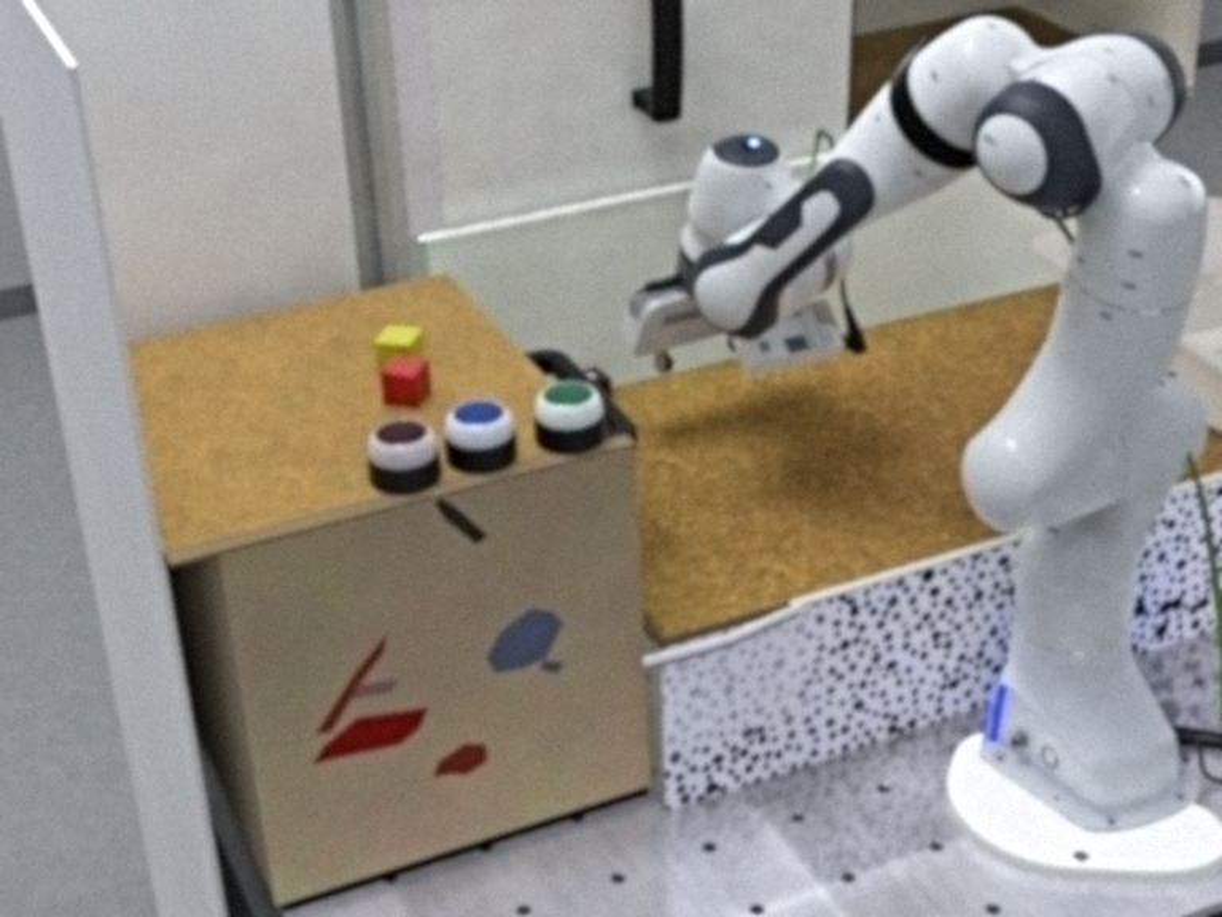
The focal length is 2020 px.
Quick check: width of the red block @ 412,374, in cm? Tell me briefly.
Close to 5 centimetres.
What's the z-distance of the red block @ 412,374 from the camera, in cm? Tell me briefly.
Roughly 187 centimetres from the viewpoint.
